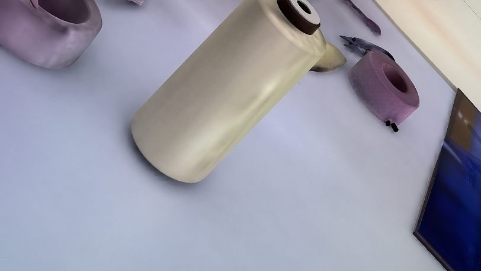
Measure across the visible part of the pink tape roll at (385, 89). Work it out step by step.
Actual size ≈ 8.0 cm
Opposite edges: (357, 61), (410, 114)
Size in the image = √((410 - 357)² + (114 - 61)²) = 75 px
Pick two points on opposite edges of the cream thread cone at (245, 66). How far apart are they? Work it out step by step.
Actual size ≈ 12.9 cm
Opposite edges: (151, 164), (308, 2)
Size in the image = √((308 - 151)² + (164 - 2)²) = 226 px
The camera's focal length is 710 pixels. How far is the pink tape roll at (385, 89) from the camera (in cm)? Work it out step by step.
Depth = focal length × actual size / size in the image = 710 × 8.0 / 75 = 75.7 cm
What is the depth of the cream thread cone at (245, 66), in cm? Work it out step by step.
Depth = focal length × actual size / size in the image = 710 × 12.9 / 226 = 40.5 cm
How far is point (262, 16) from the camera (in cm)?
37.0
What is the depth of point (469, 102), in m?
1.072
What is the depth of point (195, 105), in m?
0.397
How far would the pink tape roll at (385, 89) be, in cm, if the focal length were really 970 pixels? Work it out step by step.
Depth = focal length × actual size / size in the image = 970 × 8.0 / 75 = 103.5 cm
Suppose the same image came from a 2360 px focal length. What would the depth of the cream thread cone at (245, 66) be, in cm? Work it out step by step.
Depth = focal length × actual size / size in the image = 2360 × 12.9 / 226 = 134.7 cm
